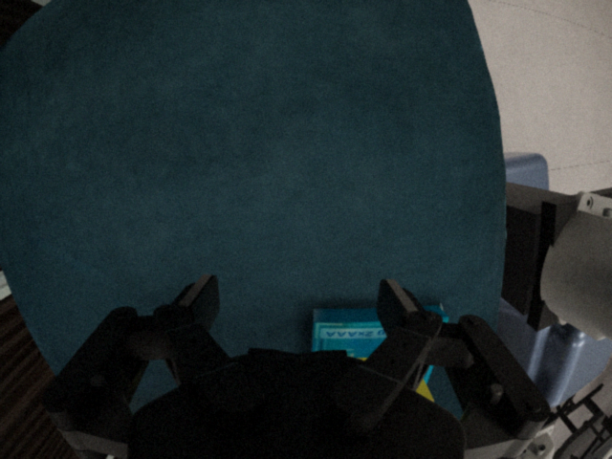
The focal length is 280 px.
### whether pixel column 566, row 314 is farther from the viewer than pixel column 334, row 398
yes

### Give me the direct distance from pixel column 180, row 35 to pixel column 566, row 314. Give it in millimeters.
520 millimeters

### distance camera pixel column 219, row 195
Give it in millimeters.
246 millimeters

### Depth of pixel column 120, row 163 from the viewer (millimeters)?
237 millimeters

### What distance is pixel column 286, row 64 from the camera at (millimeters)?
217 millimeters

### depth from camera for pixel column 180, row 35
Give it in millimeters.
206 millimeters

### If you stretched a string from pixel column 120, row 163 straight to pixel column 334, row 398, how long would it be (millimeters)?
284 millimeters

